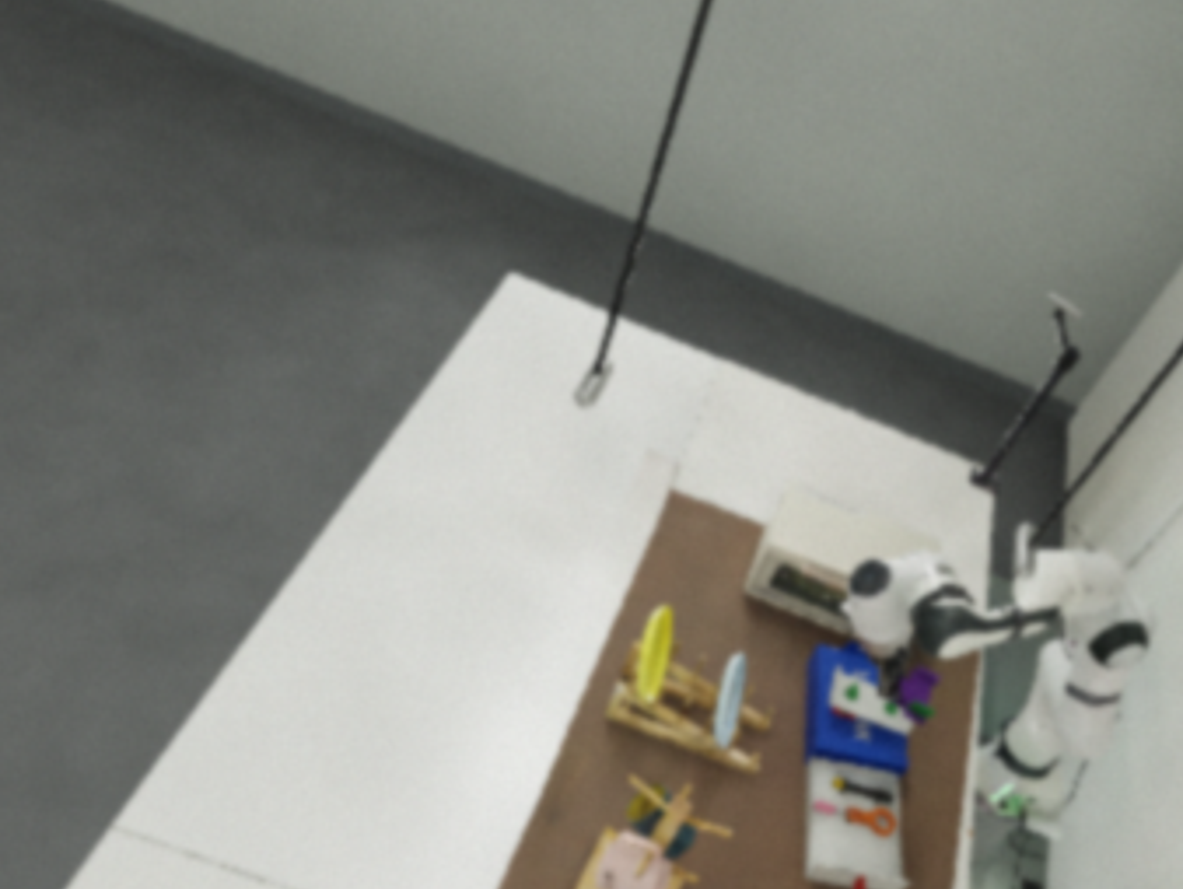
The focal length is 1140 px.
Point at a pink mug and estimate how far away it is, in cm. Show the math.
Position in the image: (614, 859)
Opposite edges: (602, 858), (668, 880)
Size in pixels = √((668 - 602)² + (880 - 858)²) = 70 px
Actual size ≈ 11.0 cm
Depth = focal length · actual size / size in pixels = 1140 · 11.0 / 70 = 179.1 cm
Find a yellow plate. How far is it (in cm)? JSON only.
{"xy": [663, 635], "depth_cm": 219.9}
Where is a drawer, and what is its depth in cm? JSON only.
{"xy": [845, 855], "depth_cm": 213.6}
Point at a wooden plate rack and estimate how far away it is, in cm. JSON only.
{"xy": [701, 687], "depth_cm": 222.4}
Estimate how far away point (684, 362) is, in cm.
296.0
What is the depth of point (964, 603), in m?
1.771
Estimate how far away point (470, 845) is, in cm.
193.9
